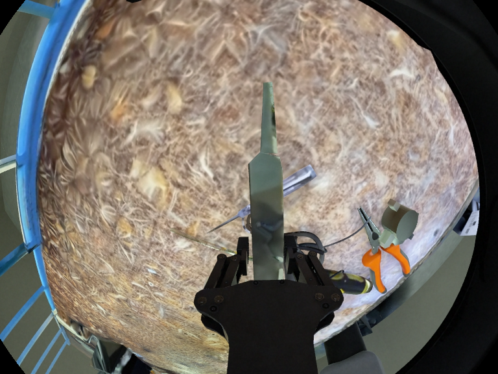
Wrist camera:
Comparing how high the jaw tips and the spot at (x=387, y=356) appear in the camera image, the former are higher.
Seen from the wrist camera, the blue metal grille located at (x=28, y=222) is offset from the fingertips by 42.3cm to the left.
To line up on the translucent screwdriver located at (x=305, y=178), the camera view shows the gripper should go up.
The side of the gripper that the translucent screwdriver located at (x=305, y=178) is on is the right.
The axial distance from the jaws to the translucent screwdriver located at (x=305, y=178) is 2.6cm.
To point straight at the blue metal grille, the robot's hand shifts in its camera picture down.
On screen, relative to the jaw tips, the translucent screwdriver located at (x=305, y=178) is higher.
